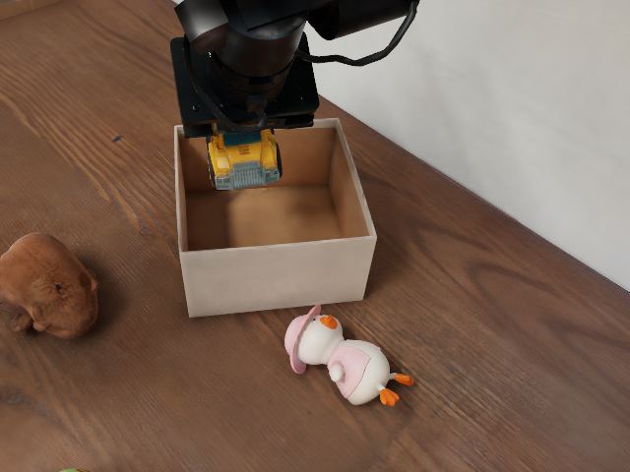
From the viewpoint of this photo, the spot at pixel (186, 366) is 57 cm away.
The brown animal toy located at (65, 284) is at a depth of 54 cm.
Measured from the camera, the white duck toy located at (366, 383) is 53 cm away.
